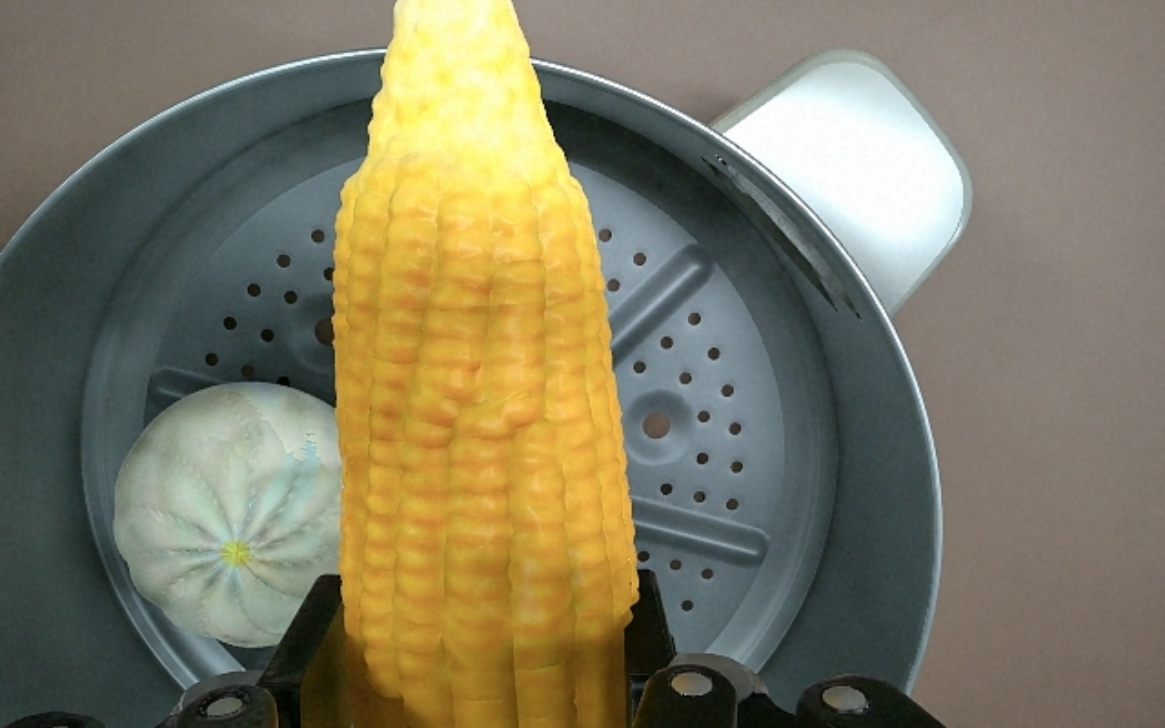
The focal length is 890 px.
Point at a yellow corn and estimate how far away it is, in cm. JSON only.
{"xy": [496, 226], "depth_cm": 11.9}
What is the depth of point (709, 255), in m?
0.279
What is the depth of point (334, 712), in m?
0.136
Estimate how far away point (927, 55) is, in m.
0.273
